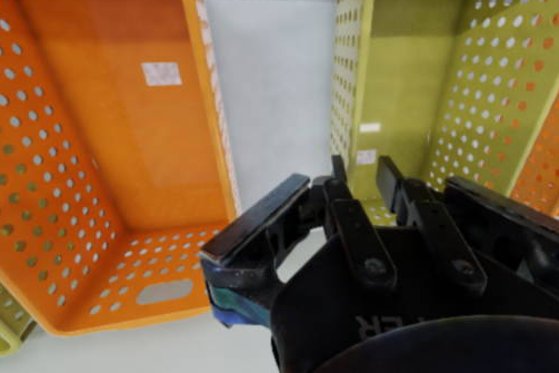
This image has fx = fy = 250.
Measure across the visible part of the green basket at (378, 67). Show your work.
Real size ≈ 19.3 cm
Edges: (334, 6), (550, 107)
Apparent size = √((550 − 334)² + (107 − 6)²) = 238 px
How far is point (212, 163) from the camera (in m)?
0.283
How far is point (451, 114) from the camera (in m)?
0.286
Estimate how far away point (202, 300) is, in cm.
23.4
